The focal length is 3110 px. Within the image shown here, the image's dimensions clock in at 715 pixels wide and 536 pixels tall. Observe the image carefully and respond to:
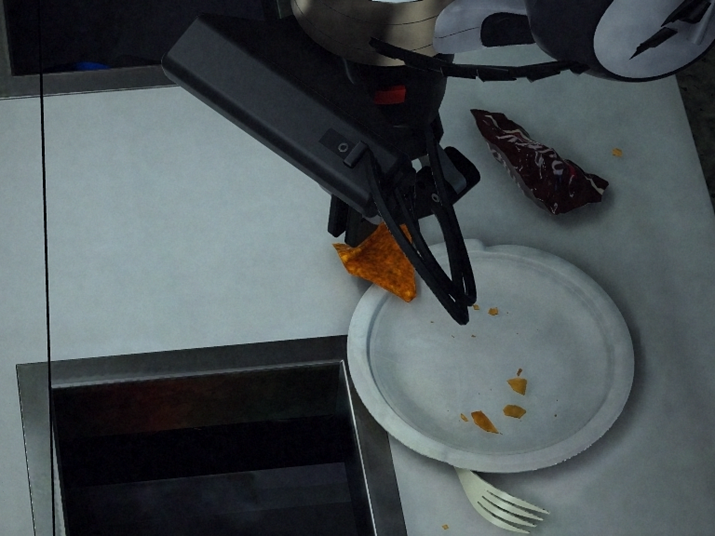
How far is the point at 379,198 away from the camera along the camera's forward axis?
4.609 ft

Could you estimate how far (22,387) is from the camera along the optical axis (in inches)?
63.52

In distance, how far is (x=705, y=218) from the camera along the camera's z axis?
171.2cm

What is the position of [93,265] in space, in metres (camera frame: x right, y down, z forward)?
(-0.141, -0.001, 1.666)

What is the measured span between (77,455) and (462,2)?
1135mm

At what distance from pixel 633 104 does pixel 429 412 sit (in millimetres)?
249

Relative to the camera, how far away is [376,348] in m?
1.63

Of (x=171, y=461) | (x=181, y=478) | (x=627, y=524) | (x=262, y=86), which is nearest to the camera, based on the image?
(x=262, y=86)

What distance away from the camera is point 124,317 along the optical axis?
1.65m

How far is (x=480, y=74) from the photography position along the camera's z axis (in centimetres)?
140.8

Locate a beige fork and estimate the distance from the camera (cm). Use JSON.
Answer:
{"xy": [478, 488], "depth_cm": 158.5}

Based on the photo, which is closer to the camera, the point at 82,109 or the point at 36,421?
the point at 36,421

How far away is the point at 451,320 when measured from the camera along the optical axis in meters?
1.66

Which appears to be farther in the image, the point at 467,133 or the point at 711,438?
the point at 467,133

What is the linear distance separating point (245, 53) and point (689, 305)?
336 mm

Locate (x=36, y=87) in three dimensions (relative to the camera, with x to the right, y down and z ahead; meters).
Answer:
(-0.179, -0.101, 1.738)

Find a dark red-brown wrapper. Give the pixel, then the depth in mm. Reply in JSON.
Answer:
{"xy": [511, 149], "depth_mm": 1708}

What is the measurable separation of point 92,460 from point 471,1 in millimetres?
1130

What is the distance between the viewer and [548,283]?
65.61 inches
